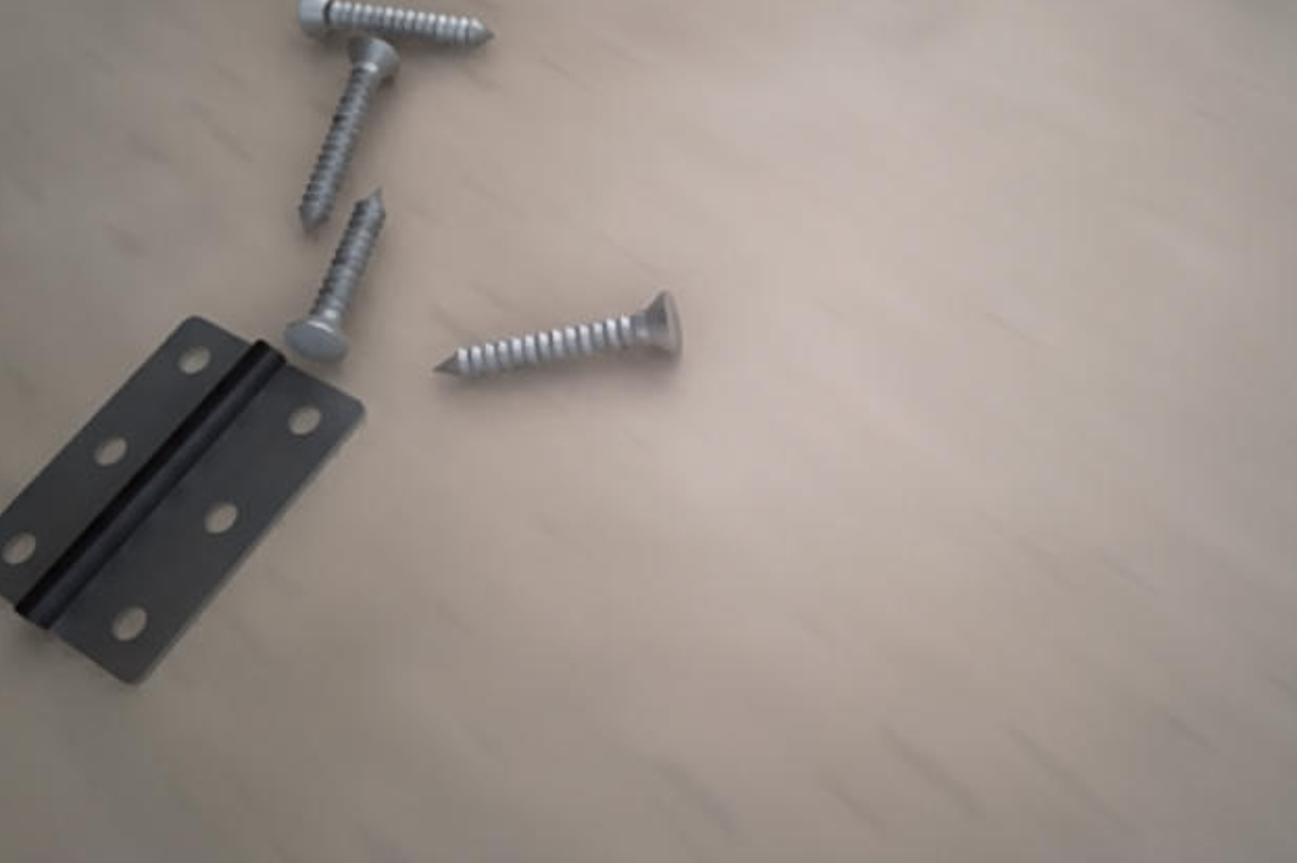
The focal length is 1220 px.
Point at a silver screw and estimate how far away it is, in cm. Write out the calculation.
Position in the image: (568, 342)
Opposite edges: (464, 379), (679, 320)
Size in the image = sqrt((679 - 464)**2 + (379 - 320)**2) = 223 px
Actual size ~ 2.6 cm
Depth = focal length * actual size / size in the image = 1220 * 2.6 / 223 = 14.2 cm
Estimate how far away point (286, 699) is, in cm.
12.4
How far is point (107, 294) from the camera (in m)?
0.156
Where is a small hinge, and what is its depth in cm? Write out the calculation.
Position in the image: (119, 563)
Opposite edges: (46, 629), (279, 350)
Size in the image = sqrt((279 - 46)**2 + (629 - 350)**2) = 363 px
Actual size ~ 3.8 cm
Depth = focal length * actual size / size in the image = 1220 * 3.8 / 363 = 12.8 cm
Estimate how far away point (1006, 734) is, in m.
0.114
